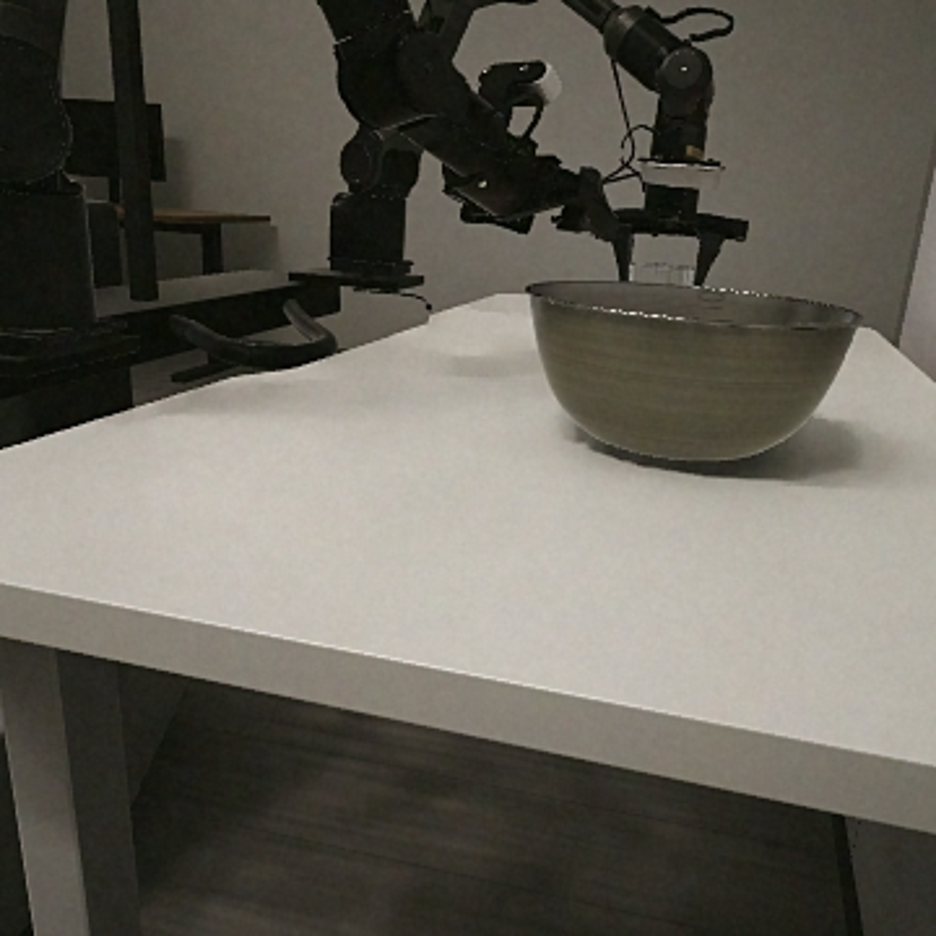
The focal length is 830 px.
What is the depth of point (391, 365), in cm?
76.3
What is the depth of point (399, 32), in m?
0.565
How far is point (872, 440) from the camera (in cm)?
61.7
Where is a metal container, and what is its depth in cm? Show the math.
Pixel: (601, 362)
Edge pixels: (541, 360), (831, 385)
Size in the image = √((831 - 541)² + (385 - 360)²) = 291 px
Actual size ≈ 17.7 cm
Distance from the camera = focal length · actual size / size in the image = 830 · 17.7 / 291 = 50.5 cm
